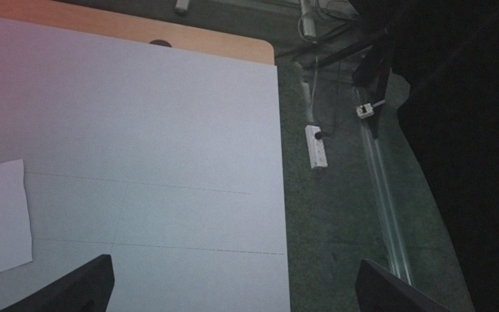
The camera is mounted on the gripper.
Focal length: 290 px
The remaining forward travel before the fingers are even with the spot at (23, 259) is twenty-one centimetres.
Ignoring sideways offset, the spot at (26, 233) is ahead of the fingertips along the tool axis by twenty-three centimetres.
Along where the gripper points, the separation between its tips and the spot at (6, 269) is twenty centimetres.
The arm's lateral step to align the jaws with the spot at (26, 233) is twenty-eight centimetres left.
